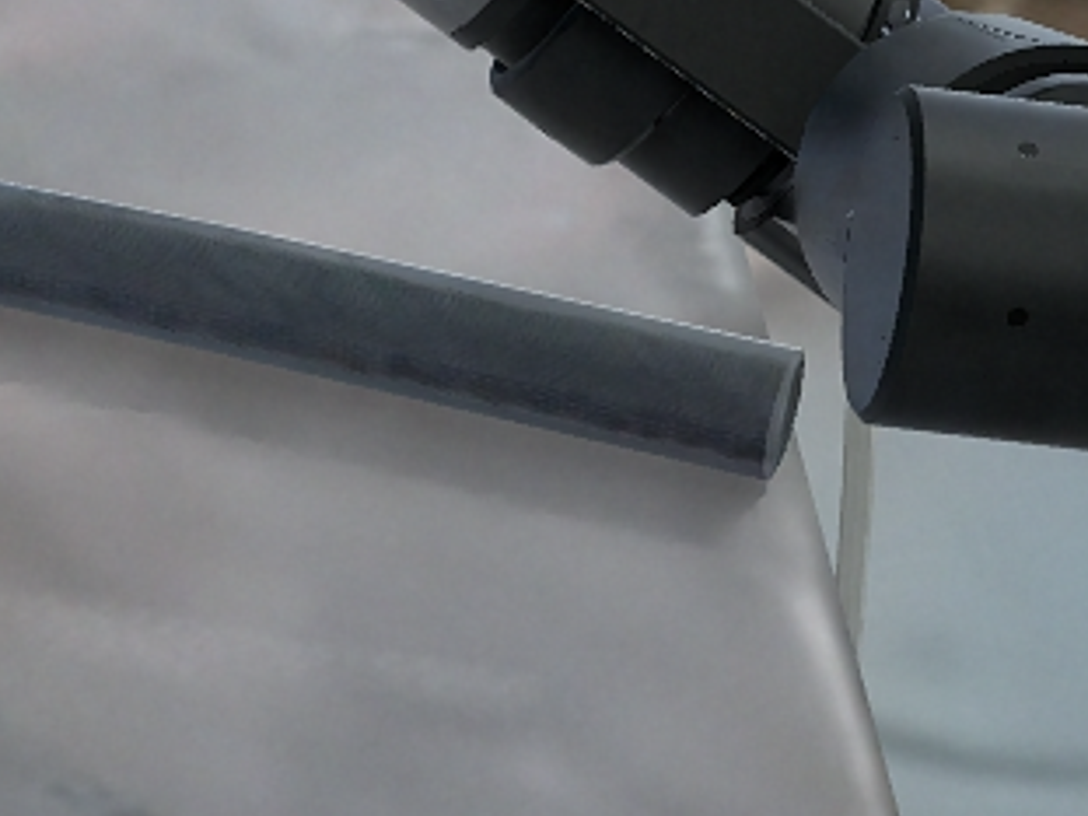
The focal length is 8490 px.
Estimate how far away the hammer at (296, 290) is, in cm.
210.6
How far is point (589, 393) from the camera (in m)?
2.10
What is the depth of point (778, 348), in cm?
210.5
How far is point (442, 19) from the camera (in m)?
1.77
